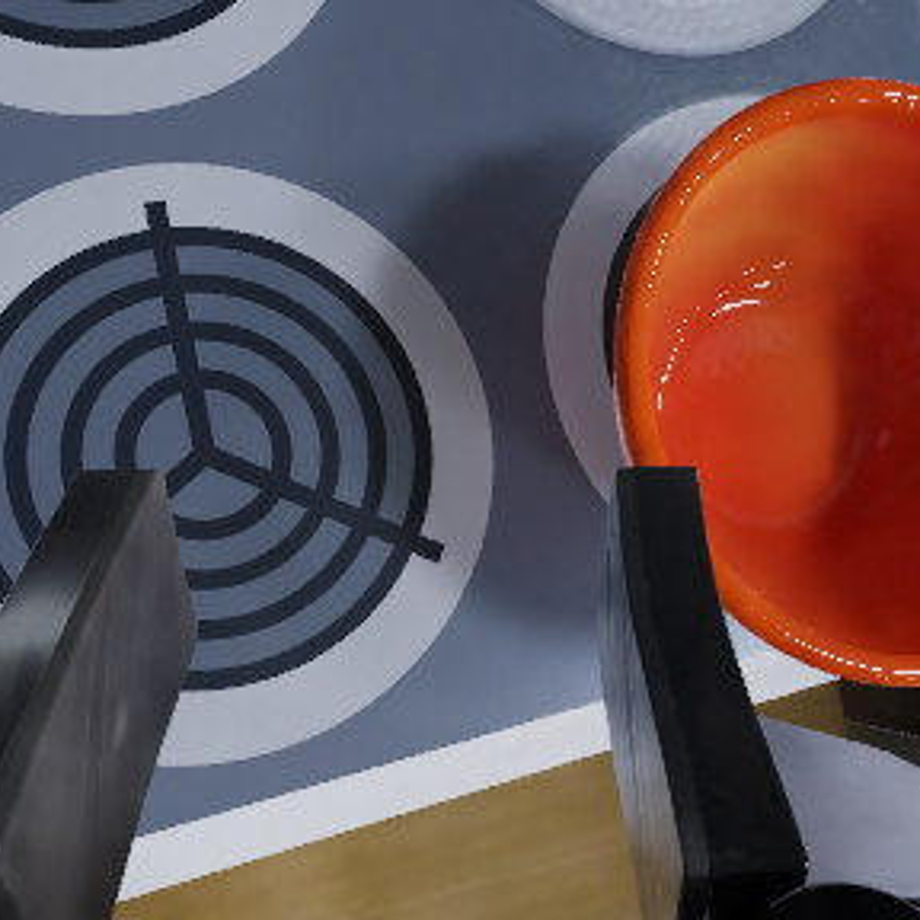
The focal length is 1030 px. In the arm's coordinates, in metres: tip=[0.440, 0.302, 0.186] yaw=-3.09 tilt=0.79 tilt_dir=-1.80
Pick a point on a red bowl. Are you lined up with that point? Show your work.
Red bowl: at (800, 250)
Where the gripper would land if it went straight down: (290, 559)
Gap right in the image ≈ 0.109 m
Gap up in the image ≈ 0.068 m
Image right, in the arm's axes = (cos(yaw), sin(yaw)) = (cos(-3.09), sin(-3.09)) = (-0.999, -0.052)
Image up, in the arm's axes = (-sin(yaw), cos(yaw)) = (0.052, -0.999)
Move = gap right × image right + gap up × image up = 0.109 × (-0.999, -0.052) + 0.068 × (0.052, -0.999) = (-0.105, -0.074) m
Goal = tip + move = (0.440, 0.302) + (-0.105, -0.074) = (0.335, 0.228) m
Distance to move = √((-0.105)² + (-0.074)²) = 0.128 m
Lined up (within 0.02 m)? 0.128 ≥ 0.02, so no
